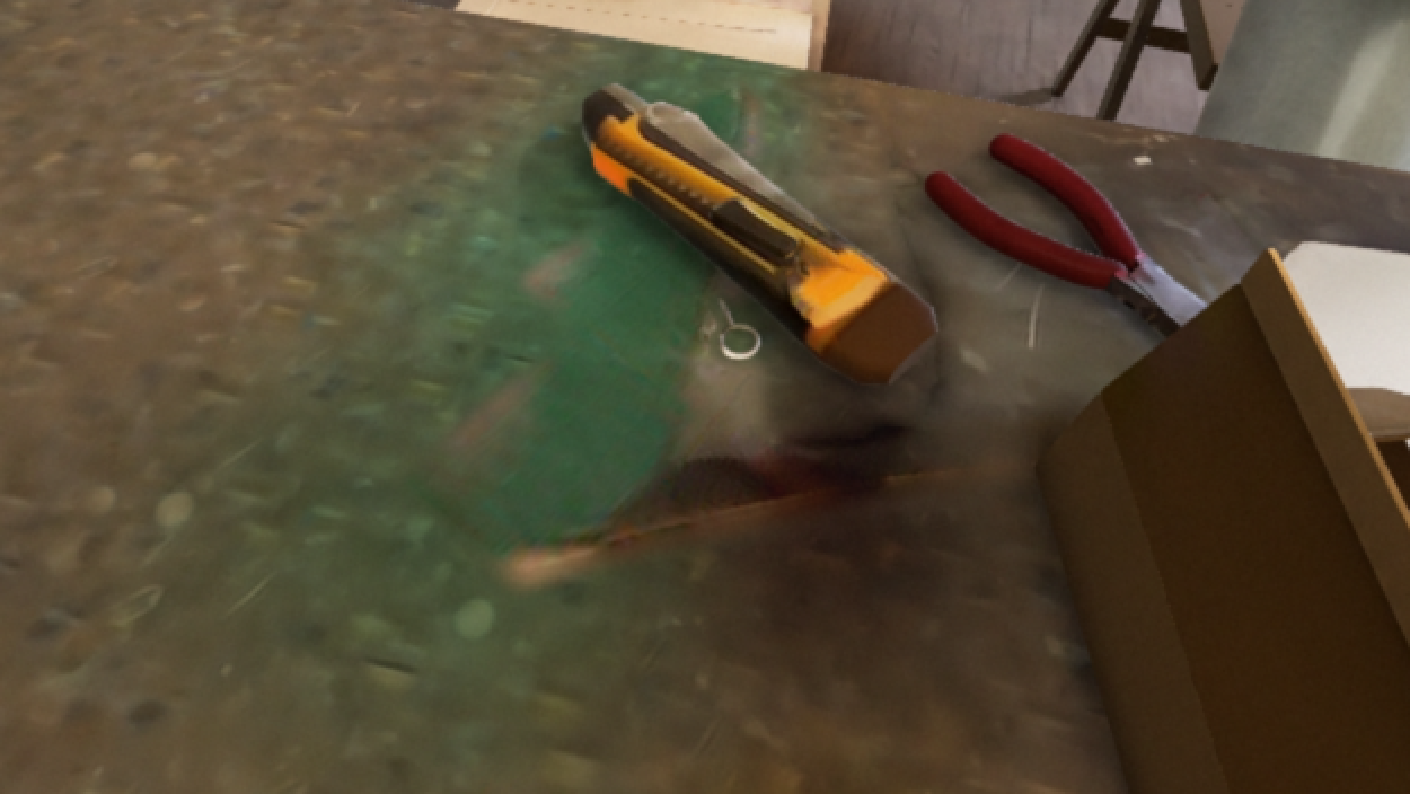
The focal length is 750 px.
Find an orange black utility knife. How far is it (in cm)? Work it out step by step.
Pixel: (741, 217)
Edges: (719, 270), (783, 192)
Span in pixels = √((783 − 719)² + (270 − 192)²) = 101 px
Physical span ≈ 3.4 cm
Distance = focal length × physical span ÷ span in pixels = 750 × 3.4 ÷ 101 = 25.2 cm
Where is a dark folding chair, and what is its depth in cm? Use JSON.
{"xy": [1208, 14], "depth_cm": 89.2}
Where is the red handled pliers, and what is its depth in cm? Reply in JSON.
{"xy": [1160, 294], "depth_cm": 24.4}
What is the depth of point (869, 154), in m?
0.291
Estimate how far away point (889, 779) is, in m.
0.175
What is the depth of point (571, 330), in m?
0.241
